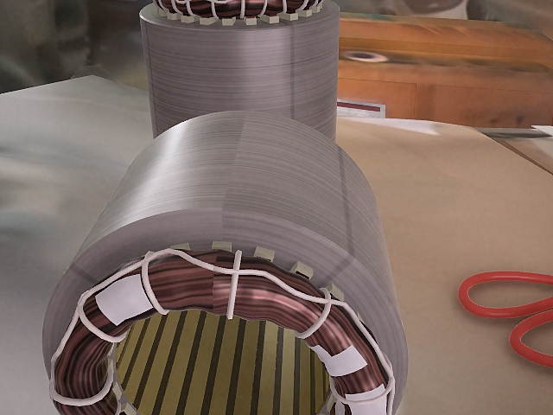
Tell me the distance between the camera and the spot at <465, 111>. (in mm)
That's 1908 mm.
distance from camera to the red handled scissors at <544, 303>? (in mm)
It's about 413 mm away.
How far back from the lens is the beige sheet at <537, 150>? (in mm)
672 mm.
How far does the red handled scissors at <544, 303> sit from the beige sheet at <537, 150>? (in mm)
Looks like 303 mm.
how far the spot at <497, 92> from the spot at <308, 280>
(in mm)
Just about 1811 mm.
Camera-to-spot at <187, 79> range? (in mm)
Approximately 484 mm.
how far is the spot at <203, 162> from the spot at <479, 277> in real life
(in mm)
Straight line: 252 mm.
